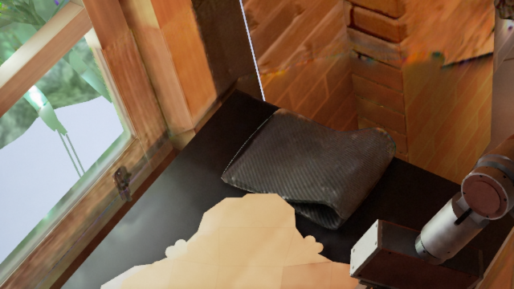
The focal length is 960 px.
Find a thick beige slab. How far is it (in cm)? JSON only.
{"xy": [206, 229], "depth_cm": 148.3}
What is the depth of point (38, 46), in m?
1.430
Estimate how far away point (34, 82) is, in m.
1.442
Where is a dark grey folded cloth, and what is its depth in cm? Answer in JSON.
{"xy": [310, 156], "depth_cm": 156.4}
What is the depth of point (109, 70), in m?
1.581
